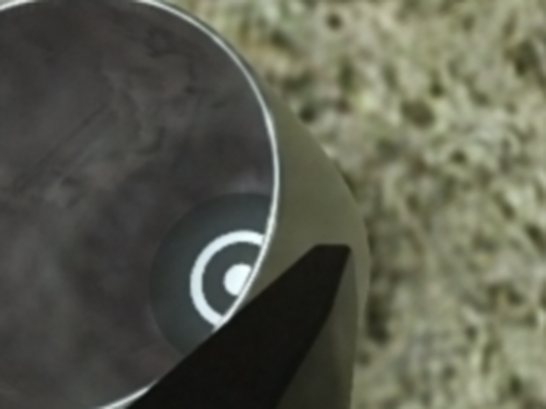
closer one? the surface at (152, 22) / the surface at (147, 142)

the surface at (152, 22)

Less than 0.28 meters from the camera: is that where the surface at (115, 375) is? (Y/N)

Y

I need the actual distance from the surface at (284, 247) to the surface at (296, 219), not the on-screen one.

0.006 meters

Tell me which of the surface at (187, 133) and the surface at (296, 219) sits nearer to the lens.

the surface at (296, 219)

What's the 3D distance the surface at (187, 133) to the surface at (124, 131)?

0.018 meters

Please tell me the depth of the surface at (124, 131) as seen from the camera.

0.198 meters

